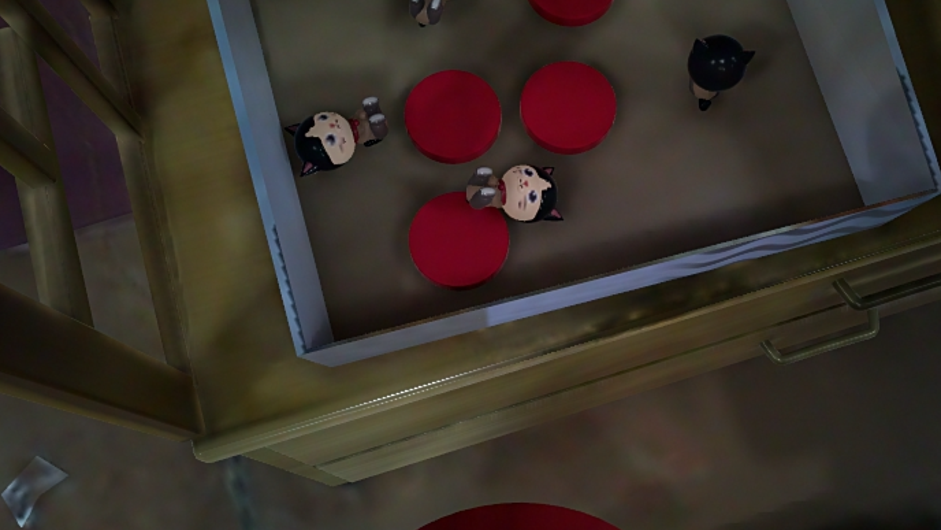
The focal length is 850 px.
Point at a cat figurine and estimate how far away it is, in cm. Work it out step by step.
Position in the image: (717, 51)
Edges: (688, 59), (737, 84)
Size in pixels = sqrt((737 - 688)**2 + (84 - 59)**2) = 55 px
Real size ~ 2.4 cm
Distance from the camera = focal length * real size / size in pixels = 850 * 2.4 / 55 = 37.1 cm
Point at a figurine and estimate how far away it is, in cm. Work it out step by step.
Position in the image: (323, 145)
Edges: (295, 151), (386, 121)
Size in pixels = sqrt((386 - 295)**2 + (151 - 121)**2) = 96 px
Real size ~ 4.3 cm
Distance from the camera = focal length * real size / size in pixels = 850 * 4.3 / 96 = 38.1 cm
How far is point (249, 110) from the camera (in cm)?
33.5
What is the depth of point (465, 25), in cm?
41.6
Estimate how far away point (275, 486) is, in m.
0.723
